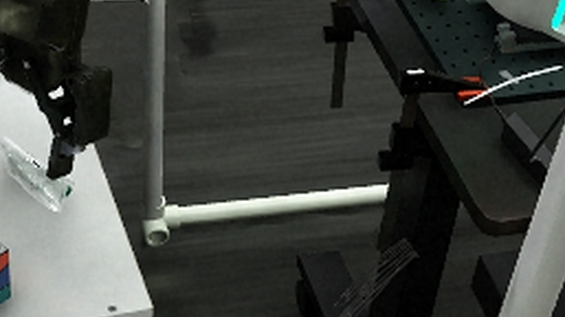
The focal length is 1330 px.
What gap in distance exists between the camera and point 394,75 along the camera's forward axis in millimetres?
1532

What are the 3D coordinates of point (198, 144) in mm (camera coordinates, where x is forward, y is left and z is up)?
(2542, 158, 27)

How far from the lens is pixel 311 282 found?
217.0cm

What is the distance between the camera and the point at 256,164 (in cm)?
251.5

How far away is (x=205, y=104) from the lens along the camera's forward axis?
263.4cm

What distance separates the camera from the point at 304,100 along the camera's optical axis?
8.777ft

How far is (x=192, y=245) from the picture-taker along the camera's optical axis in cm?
233.7

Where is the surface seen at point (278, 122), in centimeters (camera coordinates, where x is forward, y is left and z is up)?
(261.5, 0.8, 7.1)

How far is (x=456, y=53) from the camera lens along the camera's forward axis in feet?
5.03

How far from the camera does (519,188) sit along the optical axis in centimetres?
138.1

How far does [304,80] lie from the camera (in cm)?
272.4

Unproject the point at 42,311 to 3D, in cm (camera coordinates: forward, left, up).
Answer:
(112.4, 20.0, -12.8)
